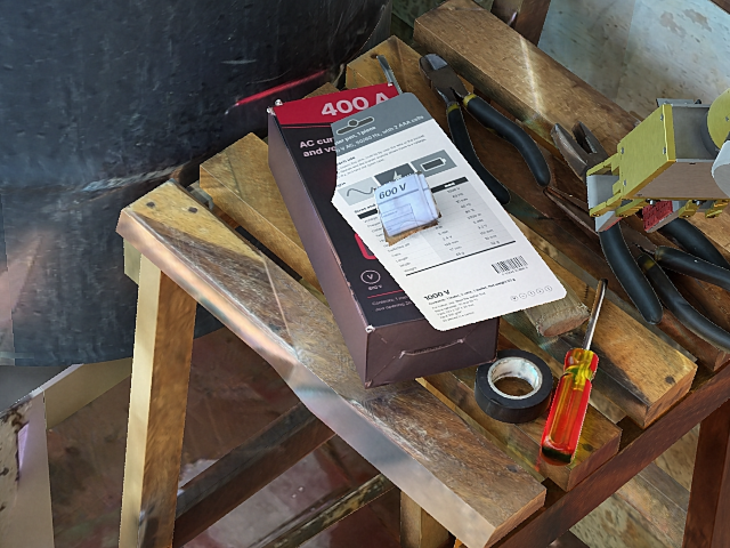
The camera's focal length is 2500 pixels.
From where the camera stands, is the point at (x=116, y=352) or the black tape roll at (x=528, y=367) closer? the black tape roll at (x=528, y=367)
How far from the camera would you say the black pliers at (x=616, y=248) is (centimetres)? 187 centimeters
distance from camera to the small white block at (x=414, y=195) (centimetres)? 180 centimeters
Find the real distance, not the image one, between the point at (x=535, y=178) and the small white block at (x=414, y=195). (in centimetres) 17 centimeters
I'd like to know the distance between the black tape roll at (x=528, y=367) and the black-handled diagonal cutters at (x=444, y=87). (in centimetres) 29 centimeters
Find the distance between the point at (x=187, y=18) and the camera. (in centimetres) 186 centimeters
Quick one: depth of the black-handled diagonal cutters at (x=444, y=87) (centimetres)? 200 centimeters
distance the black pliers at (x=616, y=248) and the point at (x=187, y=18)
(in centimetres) 36 centimeters
